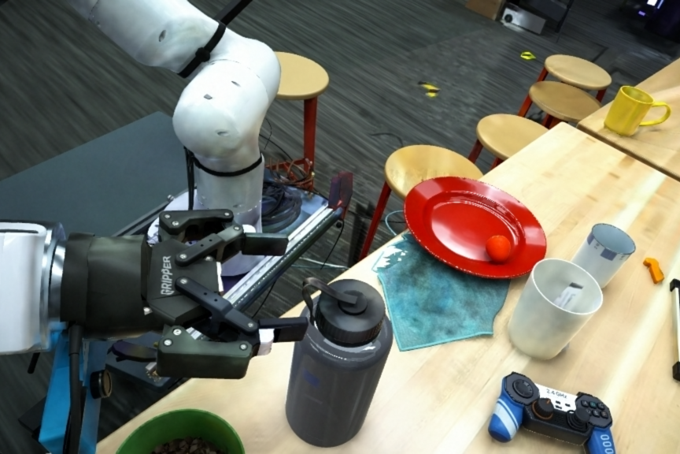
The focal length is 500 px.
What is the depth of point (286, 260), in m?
1.011
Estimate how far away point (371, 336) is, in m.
0.458
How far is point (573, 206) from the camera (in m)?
1.024
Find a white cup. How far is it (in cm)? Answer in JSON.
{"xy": [552, 306], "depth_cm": 63.5}
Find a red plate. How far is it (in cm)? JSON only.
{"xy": [470, 209], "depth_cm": 93.0}
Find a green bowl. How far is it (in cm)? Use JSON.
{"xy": [171, 424], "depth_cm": 49.7}
